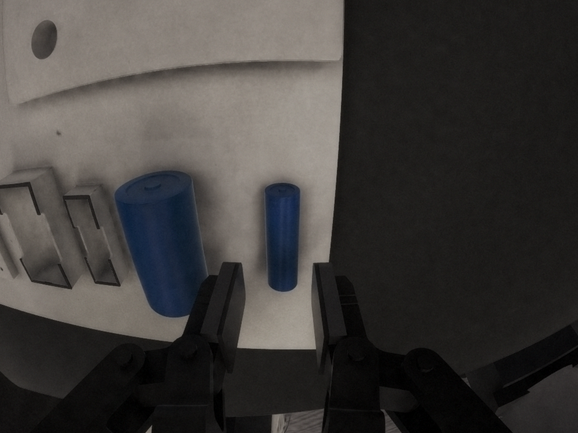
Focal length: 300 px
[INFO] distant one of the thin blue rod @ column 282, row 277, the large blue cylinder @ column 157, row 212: The thin blue rod
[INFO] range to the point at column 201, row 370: 2.6 inches
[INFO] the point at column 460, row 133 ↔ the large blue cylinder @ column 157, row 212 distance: 5.3 inches
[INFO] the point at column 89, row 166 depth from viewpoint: 4.8 inches
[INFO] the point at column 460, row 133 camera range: 4.7 inches
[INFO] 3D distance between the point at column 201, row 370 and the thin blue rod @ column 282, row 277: 2.7 inches
